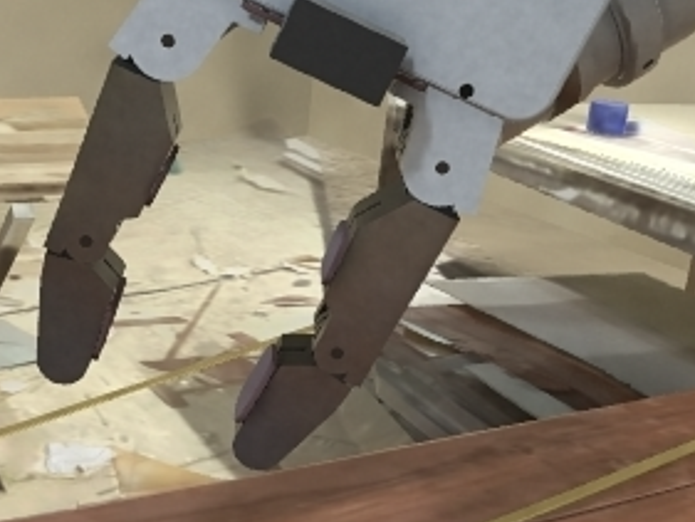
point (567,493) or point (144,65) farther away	Point (567,493).
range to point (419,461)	72.9 cm.
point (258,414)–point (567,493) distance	31.4 cm.
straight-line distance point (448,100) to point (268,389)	12.9 cm.
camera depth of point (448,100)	41.4 cm.
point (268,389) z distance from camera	44.9 cm.
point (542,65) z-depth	41.0 cm.
